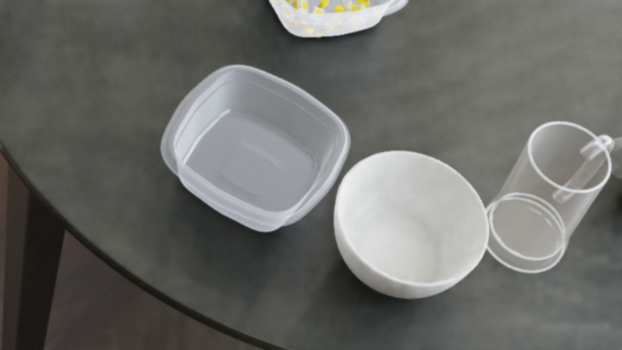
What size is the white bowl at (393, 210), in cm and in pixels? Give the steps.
Actual size ≈ 16.3 cm
Opposite edges: (357, 163), (456, 282)
Size in the image = √((456 - 357)² + (282 - 163)²) = 155 px
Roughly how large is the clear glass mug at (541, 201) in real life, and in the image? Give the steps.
Actual size ≈ 17.2 cm
Opposite edges: (504, 264), (585, 128)
Size in the image = √((585 - 504)² + (264 - 128)²) = 158 px
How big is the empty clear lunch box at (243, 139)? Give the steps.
Actual size ≈ 18.2 cm
Opposite edges: (183, 99), (326, 194)
Size in the image = √((326 - 183)² + (194 - 99)²) = 172 px
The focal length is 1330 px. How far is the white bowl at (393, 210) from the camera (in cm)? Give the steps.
Distance = focal length · actual size / size in the image = 1330 · 16.3 / 155 = 139.9 cm
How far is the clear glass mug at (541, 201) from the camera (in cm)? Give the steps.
Distance = focal length · actual size / size in the image = 1330 · 17.2 / 158 = 144.8 cm
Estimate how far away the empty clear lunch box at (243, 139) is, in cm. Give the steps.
Distance = focal length · actual size / size in the image = 1330 · 18.2 / 172 = 140.7 cm
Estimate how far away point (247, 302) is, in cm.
134.0
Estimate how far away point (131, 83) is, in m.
1.47
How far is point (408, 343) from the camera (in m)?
1.35
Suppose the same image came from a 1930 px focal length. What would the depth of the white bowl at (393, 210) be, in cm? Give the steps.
Distance = focal length · actual size / size in the image = 1930 · 16.3 / 155 = 203.0 cm
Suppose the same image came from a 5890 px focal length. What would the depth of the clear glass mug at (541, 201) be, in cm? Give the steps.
Distance = focal length · actual size / size in the image = 5890 · 17.2 / 158 = 641.2 cm
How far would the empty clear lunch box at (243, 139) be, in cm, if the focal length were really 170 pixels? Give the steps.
Distance = focal length · actual size / size in the image = 170 · 18.2 / 172 = 18.0 cm
